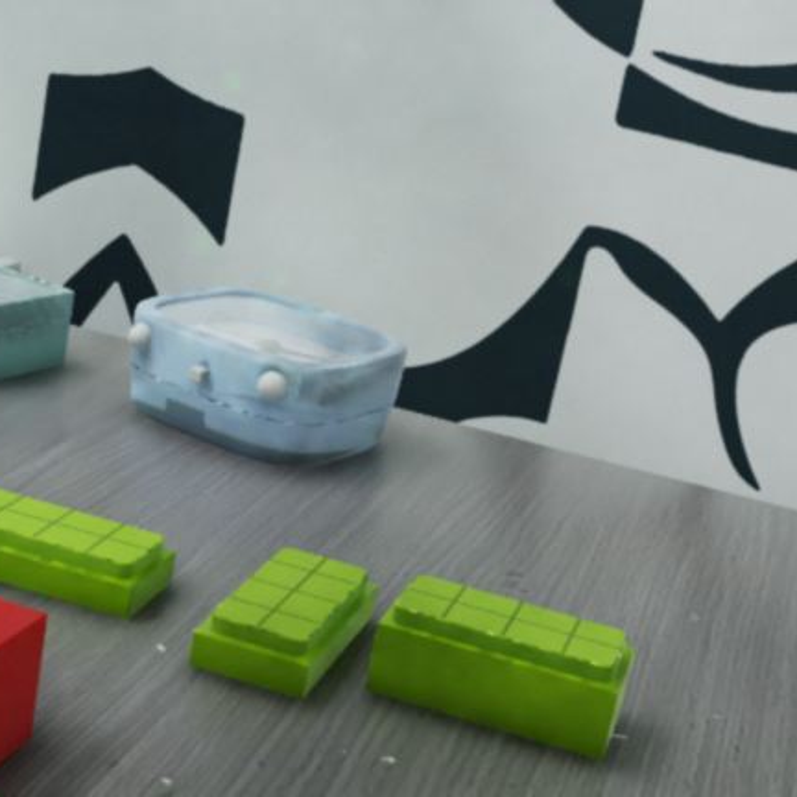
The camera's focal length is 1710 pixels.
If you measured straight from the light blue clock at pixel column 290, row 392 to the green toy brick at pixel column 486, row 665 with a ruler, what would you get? 18.5 centimeters
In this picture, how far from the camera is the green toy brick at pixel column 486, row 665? 43.7 centimeters
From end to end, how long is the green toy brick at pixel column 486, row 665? 6.5 centimeters
